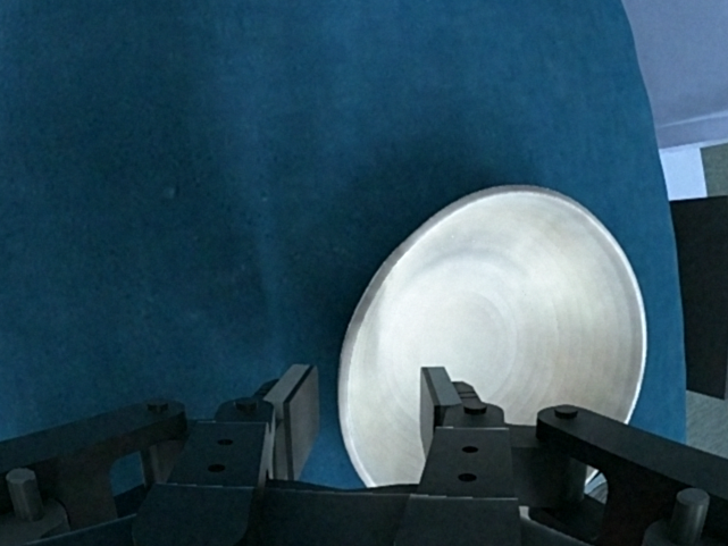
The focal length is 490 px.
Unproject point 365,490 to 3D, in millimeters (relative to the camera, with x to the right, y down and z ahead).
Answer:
(0, 33, 69)

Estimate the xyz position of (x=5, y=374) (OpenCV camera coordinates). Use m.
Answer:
(-0.141, 0.044, 0.153)

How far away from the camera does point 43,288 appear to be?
156 millimetres

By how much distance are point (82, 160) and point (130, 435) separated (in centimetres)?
12.0

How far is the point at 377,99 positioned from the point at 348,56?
0.070 ft

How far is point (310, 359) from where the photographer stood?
0.184m

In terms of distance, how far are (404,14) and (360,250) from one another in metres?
0.102

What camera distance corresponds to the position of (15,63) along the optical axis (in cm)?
14.5

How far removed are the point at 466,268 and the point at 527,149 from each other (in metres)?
0.064

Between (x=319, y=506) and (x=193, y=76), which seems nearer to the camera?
(x=319, y=506)

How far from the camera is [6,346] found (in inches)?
6.02

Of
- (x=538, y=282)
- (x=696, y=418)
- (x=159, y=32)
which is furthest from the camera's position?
(x=696, y=418)

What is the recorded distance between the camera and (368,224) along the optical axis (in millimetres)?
187

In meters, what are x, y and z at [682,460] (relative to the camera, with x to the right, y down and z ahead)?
(0.050, 0.032, 0.063)

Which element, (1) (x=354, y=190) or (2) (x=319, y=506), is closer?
(2) (x=319, y=506)

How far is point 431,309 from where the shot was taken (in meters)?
0.188

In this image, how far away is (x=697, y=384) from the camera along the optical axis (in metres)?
0.284

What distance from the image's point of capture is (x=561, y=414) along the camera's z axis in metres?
0.088

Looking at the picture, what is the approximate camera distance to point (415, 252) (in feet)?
0.542

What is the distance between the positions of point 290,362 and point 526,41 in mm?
177

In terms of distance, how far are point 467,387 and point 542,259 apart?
7.7 cm

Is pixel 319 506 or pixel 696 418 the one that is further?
pixel 696 418

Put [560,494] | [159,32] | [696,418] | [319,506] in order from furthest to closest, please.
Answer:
1. [696,418]
2. [159,32]
3. [560,494]
4. [319,506]
